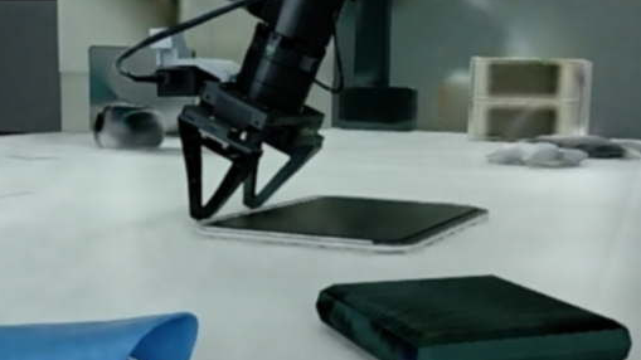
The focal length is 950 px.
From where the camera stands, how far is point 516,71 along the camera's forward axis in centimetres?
201.4

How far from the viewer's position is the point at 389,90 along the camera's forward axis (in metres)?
2.412

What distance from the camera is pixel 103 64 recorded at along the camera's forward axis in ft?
5.307

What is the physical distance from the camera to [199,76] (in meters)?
0.778

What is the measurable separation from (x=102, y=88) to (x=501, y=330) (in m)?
1.363

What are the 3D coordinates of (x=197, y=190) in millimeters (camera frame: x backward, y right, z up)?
(-740, -94, -9)

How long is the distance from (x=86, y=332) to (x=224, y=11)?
337mm

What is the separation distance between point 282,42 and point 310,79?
0.122ft

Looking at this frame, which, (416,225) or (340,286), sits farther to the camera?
(416,225)

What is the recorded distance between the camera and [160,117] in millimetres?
1548

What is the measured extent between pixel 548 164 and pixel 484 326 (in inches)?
40.17

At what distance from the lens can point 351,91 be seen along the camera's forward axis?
2445 millimetres

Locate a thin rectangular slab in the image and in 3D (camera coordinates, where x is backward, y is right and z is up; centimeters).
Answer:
(321, 229), at (-66.1, 0.1, -3.5)

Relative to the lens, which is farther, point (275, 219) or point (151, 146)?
point (151, 146)

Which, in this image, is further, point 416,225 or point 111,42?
point 111,42

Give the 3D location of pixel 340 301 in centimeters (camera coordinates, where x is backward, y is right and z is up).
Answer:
(-39.6, 0.8, -5.1)

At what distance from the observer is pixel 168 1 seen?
6.221 ft

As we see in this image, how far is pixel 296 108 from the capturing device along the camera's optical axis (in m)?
0.748
